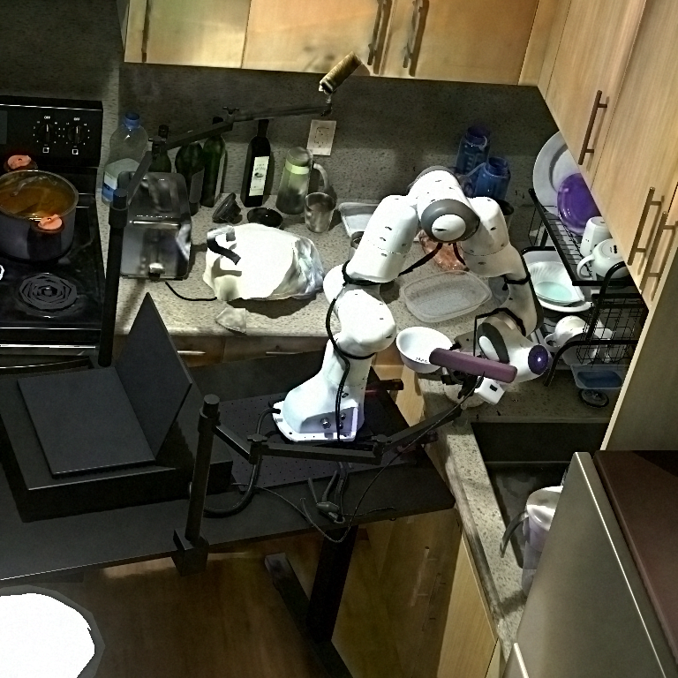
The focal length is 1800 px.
camera-to-black dish rack located at <562, 256> distance - 14.8 ft
camera-to-white bag located at <233, 275> distance - 15.3 ft
straight-line distance the spot at <343, 279> to the cabinet door located at <603, 25> - 2.9 ft
viewer distance to the cabinet door located at <603, 25> - 13.9 ft
the black open box located at <106, 437> camera range - 13.4 ft
farther from lens, the spot at <571, 590> or the spot at <237, 440> - the spot at <237, 440>
the spot at <593, 607> z-depth - 10.1 ft
the spot at <32, 503> range from camera - 13.0 ft
